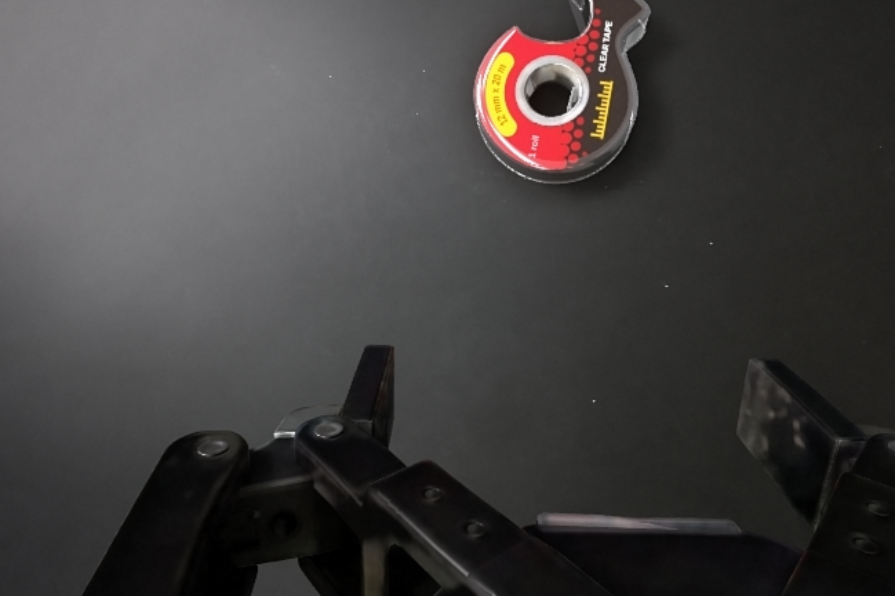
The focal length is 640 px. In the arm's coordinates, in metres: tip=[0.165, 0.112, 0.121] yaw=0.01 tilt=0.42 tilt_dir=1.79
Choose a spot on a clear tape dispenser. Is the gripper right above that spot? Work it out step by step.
Clear tape dispenser: pixel (581, 140)
Going straight down, the gripper lands at: (541, 355)
Offset right in the picture ~ 0.015 m
Offset up in the picture ~ 0.088 m
Picture right, in the arm's axes = (cos(yaw), sin(yaw)) = (cos(0.01), sin(0.01)) = (1.000, 0.010)
Picture up, in the arm's axes = (-sin(yaw), cos(yaw)) = (-0.010, 1.000)
Move = offset right * picture right + offset up * picture up = 0.015 * (1.000, 0.010) + 0.088 * (-0.010, 1.000) = (0.014, 0.088) m
New position = tip + move = (0.165, 0.112) + (0.014, 0.088) = (0.179, 0.200) m
Length of the move = sqrt(0.014**2 + 0.088**2) = 0.089 m
Lined up (within 0.02 m)? 0.089 >= 0.02, so no
